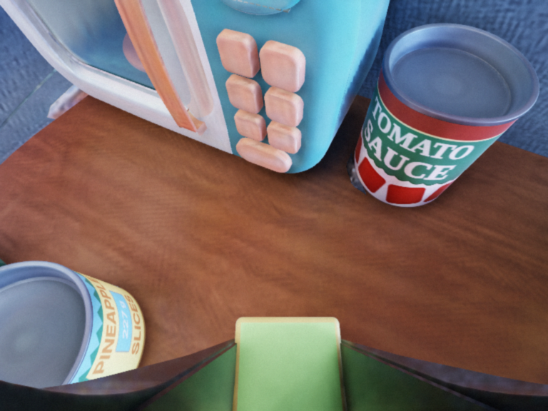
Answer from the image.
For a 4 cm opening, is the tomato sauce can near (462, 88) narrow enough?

No.

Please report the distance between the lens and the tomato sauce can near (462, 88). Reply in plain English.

The tomato sauce can near (462, 88) sits 14.3 cm from the camera.

